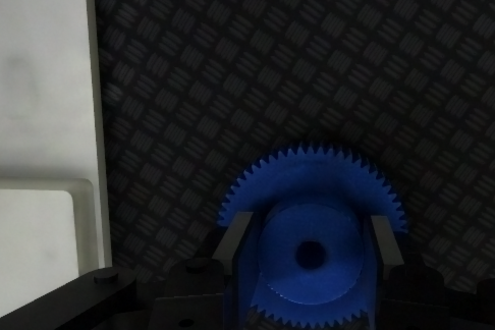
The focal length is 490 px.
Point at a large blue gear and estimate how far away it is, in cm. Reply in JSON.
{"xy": [316, 207], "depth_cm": 14.5}
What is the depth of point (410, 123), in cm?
16.6
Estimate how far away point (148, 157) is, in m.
0.170
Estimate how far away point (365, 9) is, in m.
0.159
